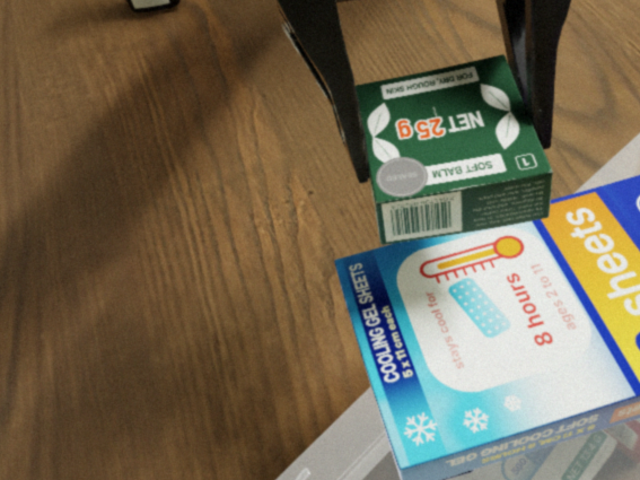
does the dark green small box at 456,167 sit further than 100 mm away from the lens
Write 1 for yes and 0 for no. 1
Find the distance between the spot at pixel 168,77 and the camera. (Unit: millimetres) 618
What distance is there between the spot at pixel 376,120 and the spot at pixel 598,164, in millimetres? 280
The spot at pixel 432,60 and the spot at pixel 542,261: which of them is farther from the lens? spot at pixel 432,60
